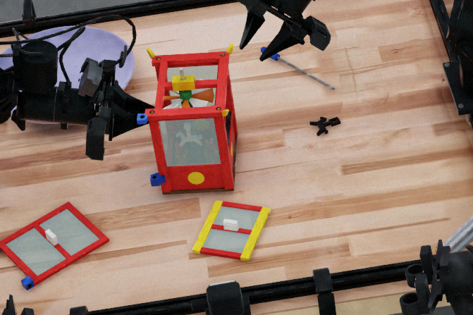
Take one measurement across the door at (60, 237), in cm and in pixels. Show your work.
Physical span: about 13.5 cm
Opposite edges: (15, 264), (89, 220)
Span in pixels = sqrt((89 - 15)^2 + (264 - 220)^2) = 86 px
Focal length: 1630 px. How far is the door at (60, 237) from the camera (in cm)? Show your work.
Depth = focal length * physical span / span in pixels = 1630 * 13.5 / 86 = 255.9 cm
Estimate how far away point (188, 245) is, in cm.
247.5
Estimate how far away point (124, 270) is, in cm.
244.7
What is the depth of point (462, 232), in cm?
233.6
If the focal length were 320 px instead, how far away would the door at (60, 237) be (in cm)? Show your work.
Depth = focal length * physical span / span in pixels = 320 * 13.5 / 86 = 50.2 cm
